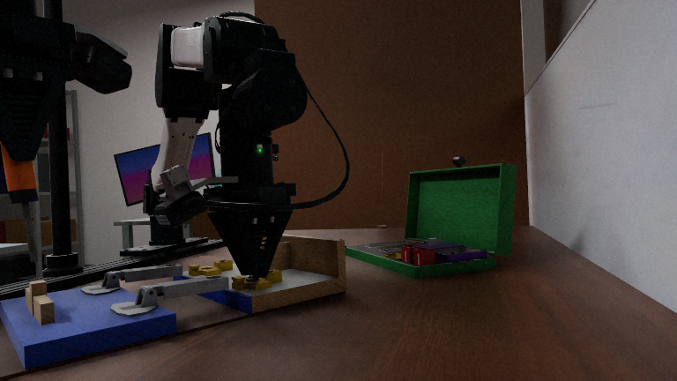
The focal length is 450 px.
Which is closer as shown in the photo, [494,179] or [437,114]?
[494,179]

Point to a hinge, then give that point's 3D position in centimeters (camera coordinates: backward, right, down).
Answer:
(145, 308), at (-41.5, -17.9, 10.9)

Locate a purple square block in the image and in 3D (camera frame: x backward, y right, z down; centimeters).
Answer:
[442, 250], at (-70.2, 16.2, 9.3)

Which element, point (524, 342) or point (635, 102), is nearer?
point (524, 342)

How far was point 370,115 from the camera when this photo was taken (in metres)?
1.374

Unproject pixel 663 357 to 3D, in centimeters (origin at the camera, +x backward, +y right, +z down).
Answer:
(-31.2, 22.6, 11.6)

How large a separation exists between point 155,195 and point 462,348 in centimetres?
67.2

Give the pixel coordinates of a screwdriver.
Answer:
[21,186]

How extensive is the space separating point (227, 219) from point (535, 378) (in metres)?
0.339

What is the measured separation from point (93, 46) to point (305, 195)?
41.39 inches

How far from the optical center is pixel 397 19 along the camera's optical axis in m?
1.358

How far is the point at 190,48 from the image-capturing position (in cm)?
59.4

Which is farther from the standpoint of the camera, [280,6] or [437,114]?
[280,6]

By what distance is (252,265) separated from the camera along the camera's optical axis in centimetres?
47.8

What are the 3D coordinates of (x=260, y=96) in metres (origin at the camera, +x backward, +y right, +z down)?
(-0.407, -0.071, -0.085)

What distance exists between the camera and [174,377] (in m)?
0.315

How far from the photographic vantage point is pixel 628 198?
1.693 feet

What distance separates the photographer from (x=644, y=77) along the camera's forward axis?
458mm

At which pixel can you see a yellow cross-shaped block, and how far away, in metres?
[272,274], 0.513 metres

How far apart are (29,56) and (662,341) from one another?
1.728ft

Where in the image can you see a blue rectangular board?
(65,324)

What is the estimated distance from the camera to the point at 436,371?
305mm

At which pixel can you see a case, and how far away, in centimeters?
(432,207), 86.7 centimeters
